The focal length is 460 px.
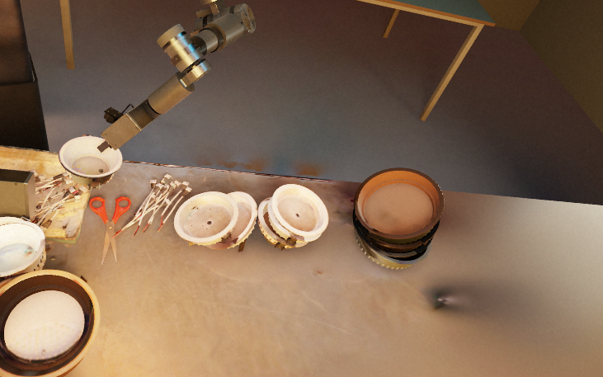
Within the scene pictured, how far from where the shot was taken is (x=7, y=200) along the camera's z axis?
0.83 m

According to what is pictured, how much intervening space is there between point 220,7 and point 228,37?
18.7 cm

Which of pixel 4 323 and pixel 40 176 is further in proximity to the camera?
pixel 40 176

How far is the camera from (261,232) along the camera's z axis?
3.478 ft

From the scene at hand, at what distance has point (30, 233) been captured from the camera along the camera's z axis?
83.6 centimetres

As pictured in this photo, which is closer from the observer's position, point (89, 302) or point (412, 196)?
point (89, 302)

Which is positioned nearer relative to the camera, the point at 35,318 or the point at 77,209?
the point at 35,318

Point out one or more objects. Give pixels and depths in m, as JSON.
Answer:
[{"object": "large white housing", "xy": [299, 210], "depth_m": 1.088}, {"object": "white round container", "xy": [86, 160], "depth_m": 1.011}, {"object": "red handled scissors", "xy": [109, 230], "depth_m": 0.987}, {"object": "black housing", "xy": [27, 326], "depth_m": 0.742}]

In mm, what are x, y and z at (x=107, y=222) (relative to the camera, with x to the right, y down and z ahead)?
(-427, 74, 999)

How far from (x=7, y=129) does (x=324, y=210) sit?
3.082 ft

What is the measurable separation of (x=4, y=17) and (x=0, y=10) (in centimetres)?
2.0

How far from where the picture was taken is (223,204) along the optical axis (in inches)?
41.63

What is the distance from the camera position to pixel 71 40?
7.402 ft

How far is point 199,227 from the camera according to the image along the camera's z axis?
1.02m

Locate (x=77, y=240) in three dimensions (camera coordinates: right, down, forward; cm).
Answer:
(-47.3, 11.0, 95.7)

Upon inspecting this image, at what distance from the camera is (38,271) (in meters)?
0.75

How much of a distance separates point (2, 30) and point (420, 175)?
107.3 cm

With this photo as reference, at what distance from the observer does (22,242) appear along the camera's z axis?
2.770 feet
